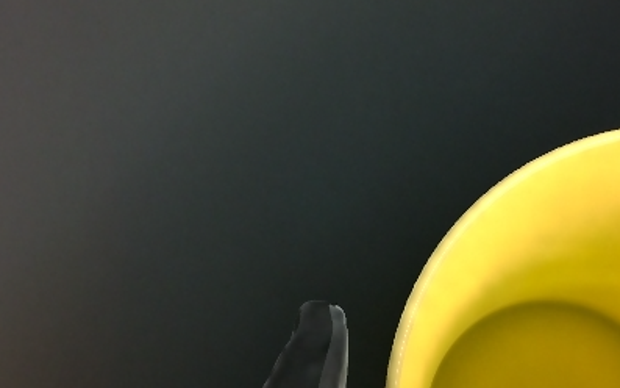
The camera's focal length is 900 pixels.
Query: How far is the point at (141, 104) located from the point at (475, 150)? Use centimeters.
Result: I get 7.6 centimeters.
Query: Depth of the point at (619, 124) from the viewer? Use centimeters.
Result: It's about 19.9 centimeters away.
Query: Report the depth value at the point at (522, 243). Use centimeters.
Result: The depth is 14.4 centimeters.
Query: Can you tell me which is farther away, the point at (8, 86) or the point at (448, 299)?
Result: That would be the point at (8, 86).
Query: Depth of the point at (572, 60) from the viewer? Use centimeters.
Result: Approximately 20.3 centimeters.
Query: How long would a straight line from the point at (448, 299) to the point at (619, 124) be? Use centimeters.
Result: Around 8.3 centimeters, point to point.
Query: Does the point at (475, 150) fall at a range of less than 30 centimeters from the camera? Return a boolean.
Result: True
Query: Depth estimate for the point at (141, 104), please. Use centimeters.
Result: 20.3 centimeters or so.
